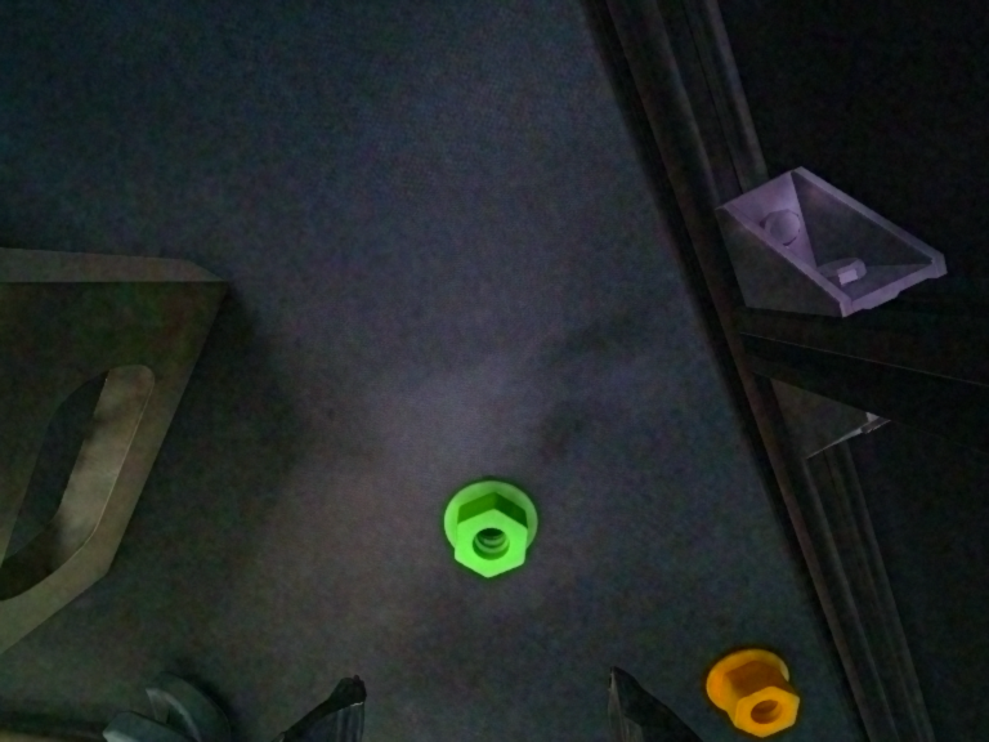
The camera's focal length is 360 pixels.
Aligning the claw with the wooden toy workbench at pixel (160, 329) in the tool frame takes 8.9 cm left and 7.3 cm up.
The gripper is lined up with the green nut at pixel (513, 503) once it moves 0.8 cm right and 0.8 cm up.
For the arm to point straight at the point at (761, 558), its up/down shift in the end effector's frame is 2.0 cm down.
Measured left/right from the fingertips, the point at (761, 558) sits 10.5 cm right.
